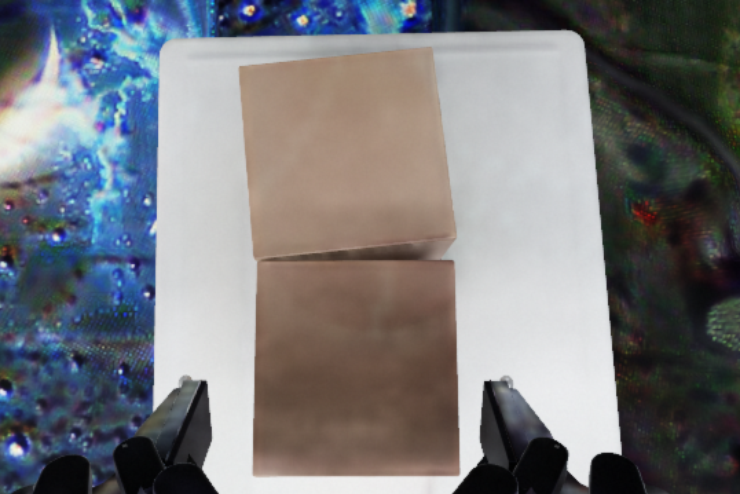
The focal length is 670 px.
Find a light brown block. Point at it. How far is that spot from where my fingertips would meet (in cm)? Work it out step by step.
Where the fingertips would meet: at (347, 381), depth: about 20.4 cm
Light brown block: at (378, 358), depth: about 18.6 cm
Ahead = object depth - fingertip depth = 18.6 - 20.4 = -1.8 cm
Right of the fingertips: about 0.9 cm
Down from the fingertips: about -1.0 cm
Straight-line distance = sqrt(ahead^2 + right^2 + down^2) = sqrt((-1.8)^2 + 0.9^2 + (-1.0)^2) = 2.2 cm
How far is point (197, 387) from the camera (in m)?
0.183
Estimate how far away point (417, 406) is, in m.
0.184
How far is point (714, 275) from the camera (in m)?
0.429
